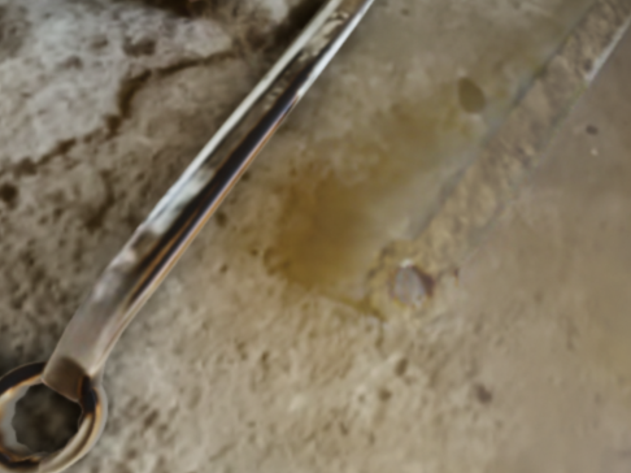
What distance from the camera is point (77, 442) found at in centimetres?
11.3

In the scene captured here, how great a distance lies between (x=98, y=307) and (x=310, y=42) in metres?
0.11

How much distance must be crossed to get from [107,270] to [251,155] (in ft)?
0.18

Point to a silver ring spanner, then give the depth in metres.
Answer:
[85, 370], 0.112 metres

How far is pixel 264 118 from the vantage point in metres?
0.14

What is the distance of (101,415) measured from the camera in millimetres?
120

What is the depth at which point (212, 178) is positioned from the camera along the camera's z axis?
130mm

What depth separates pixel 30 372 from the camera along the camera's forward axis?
0.12 meters

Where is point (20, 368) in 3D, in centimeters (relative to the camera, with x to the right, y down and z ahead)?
(-7.9, 3.6, 11.5)

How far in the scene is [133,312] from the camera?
0.373 ft

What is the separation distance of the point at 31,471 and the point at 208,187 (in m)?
0.09

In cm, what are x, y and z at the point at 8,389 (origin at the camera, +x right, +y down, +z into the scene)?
(-8.1, 4.1, 11.4)

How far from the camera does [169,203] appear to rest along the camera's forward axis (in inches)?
4.87

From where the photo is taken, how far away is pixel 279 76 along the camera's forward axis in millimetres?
148
